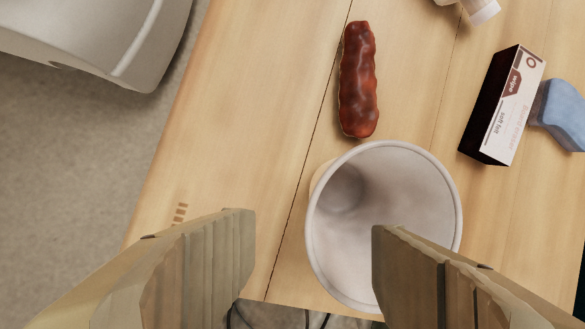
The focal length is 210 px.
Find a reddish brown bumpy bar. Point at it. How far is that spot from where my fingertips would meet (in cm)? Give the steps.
Where the fingertips would meet: at (315, 246), depth ~ 10.3 cm
Reddish brown bumpy bar: at (353, 66), depth ~ 22.2 cm
Forward = object depth - fingertip depth = 22.2 - 10.3 = 11.9 cm
Right of the fingertips ~ 3.8 cm
Down from the fingertips ~ -13.0 cm
Straight-line distance = sqrt(forward**2 + right**2 + down**2) = sqrt(11.9**2 + 3.8**2 + (-13.0)**2) = 18.0 cm
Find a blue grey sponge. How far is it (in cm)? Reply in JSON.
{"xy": [551, 106], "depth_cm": 28.9}
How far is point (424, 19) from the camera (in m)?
0.28
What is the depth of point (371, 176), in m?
0.22
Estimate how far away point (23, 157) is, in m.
0.55
